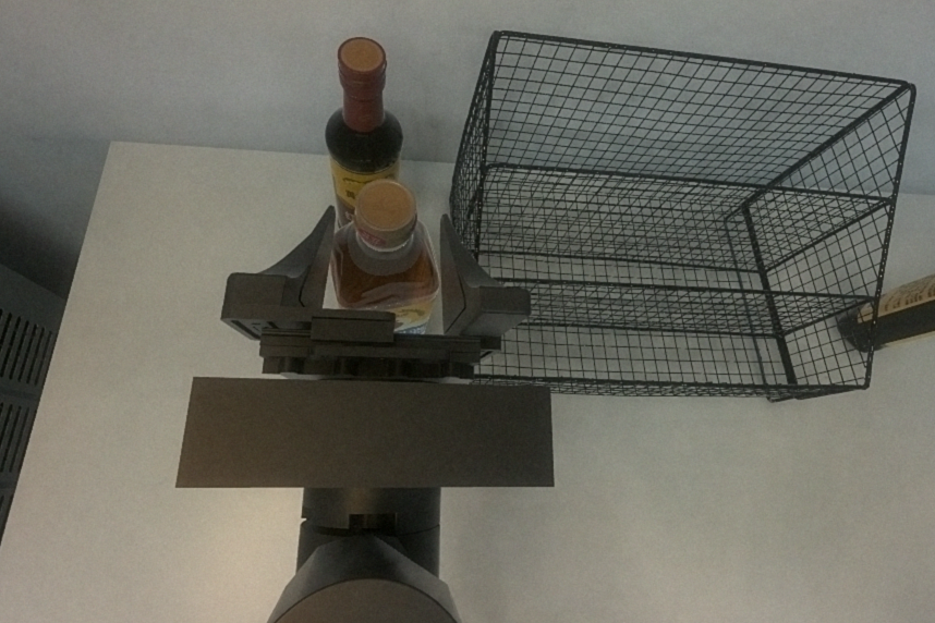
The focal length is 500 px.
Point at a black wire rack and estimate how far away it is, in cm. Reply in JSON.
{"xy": [789, 373], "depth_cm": 51.0}
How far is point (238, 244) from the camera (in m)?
0.521
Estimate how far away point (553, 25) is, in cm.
41.7
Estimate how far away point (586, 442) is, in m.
0.497
